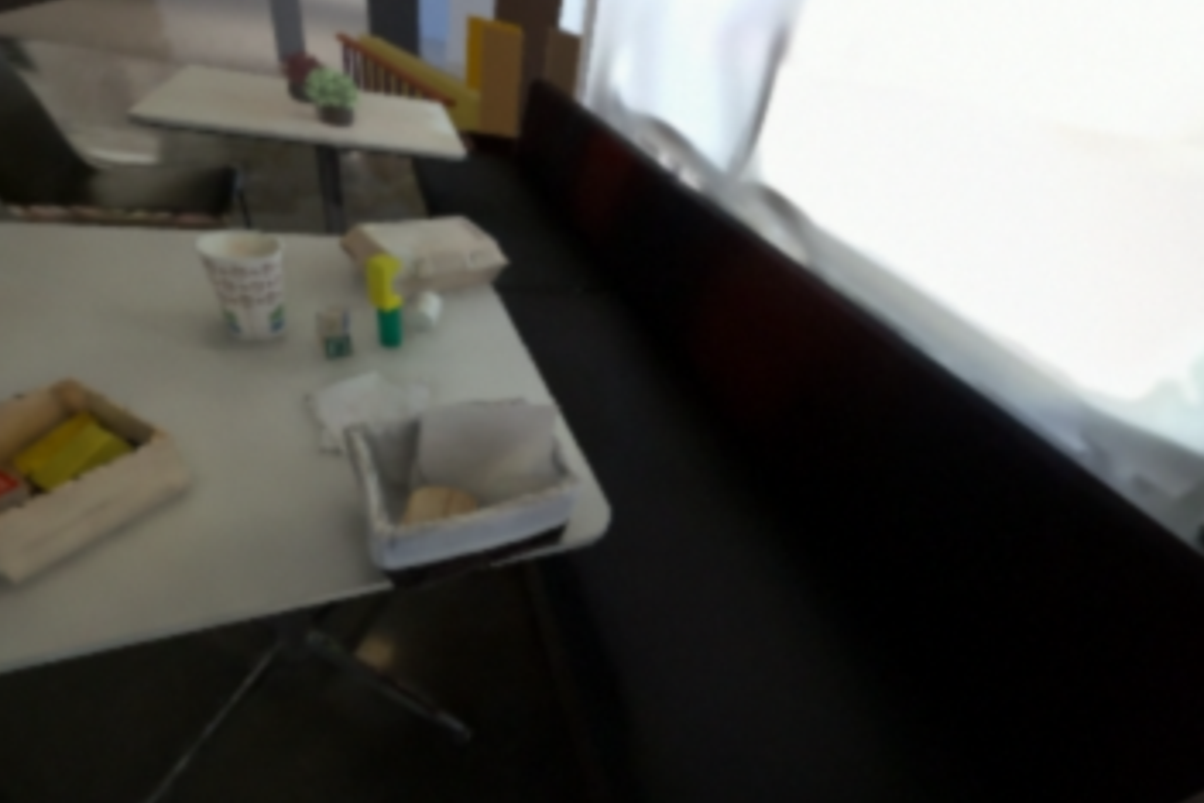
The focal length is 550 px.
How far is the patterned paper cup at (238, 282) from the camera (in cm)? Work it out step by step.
Actual span ~ 13.2 cm
Edges: (238, 229), (238, 336)
Apparent span = 336 - 229 = 107 px
Distance = focal length * actual span / apparent span = 550 * 13.2 / 107 = 67.9 cm
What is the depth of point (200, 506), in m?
0.496
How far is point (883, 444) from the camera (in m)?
0.881
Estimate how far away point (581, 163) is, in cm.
194.4
